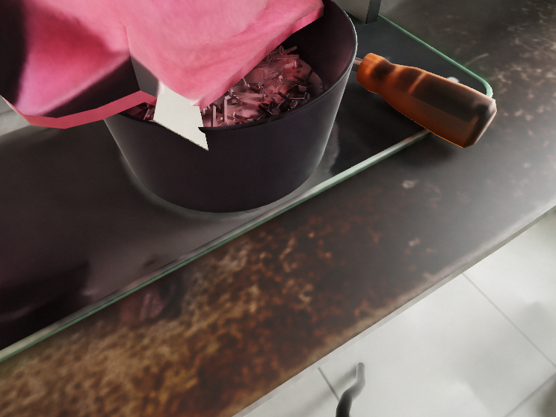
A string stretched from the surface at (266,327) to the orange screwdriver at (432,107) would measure 19.3cm.
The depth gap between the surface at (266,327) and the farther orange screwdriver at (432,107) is 5.7cm.
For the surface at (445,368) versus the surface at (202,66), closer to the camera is the surface at (202,66).
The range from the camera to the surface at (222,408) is 19.1cm.
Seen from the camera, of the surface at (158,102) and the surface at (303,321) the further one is the surface at (303,321).
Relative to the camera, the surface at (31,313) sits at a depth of 21.1cm.
